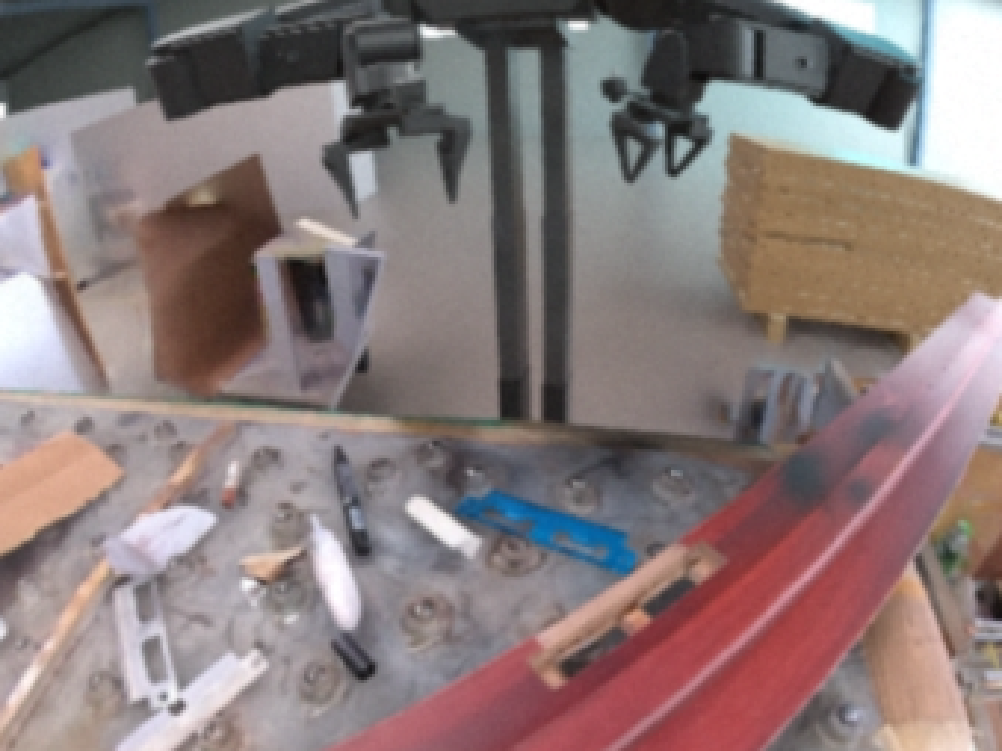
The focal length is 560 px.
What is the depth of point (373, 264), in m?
1.538
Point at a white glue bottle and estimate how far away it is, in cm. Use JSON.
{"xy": [344, 586], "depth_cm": 32.6}
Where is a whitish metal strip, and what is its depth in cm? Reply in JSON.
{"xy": [232, 678], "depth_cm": 29.8}
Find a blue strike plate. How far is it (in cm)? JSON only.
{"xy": [518, 512], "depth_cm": 42.6}
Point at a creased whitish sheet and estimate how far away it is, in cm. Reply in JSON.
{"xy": [158, 536], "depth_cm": 40.1}
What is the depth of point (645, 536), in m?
0.402
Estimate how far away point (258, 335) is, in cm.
195.1
